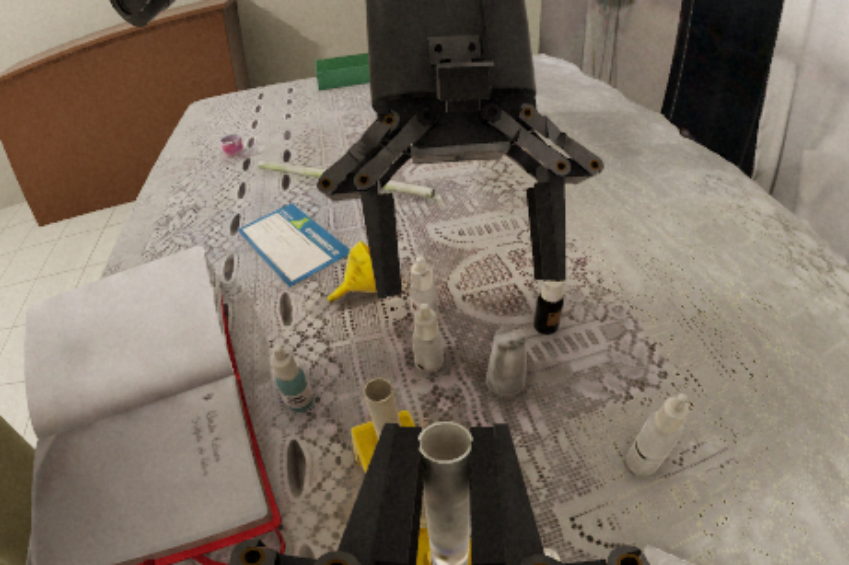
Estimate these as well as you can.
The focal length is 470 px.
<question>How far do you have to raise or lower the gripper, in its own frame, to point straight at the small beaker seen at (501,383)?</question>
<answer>Down: 9.1 centimetres</answer>
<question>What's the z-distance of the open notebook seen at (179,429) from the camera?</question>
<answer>30.0 centimetres</answer>
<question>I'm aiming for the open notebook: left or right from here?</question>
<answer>Left</answer>
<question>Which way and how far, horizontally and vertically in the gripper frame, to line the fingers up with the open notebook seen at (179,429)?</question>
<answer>Left: 21.4 centimetres, down: 11.5 centimetres</answer>
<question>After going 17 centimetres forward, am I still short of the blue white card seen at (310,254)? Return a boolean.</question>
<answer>True</answer>
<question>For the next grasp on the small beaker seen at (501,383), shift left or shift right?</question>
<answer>Right</answer>
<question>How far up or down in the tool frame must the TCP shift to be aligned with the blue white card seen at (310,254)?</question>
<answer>Down: 4.0 centimetres</answer>
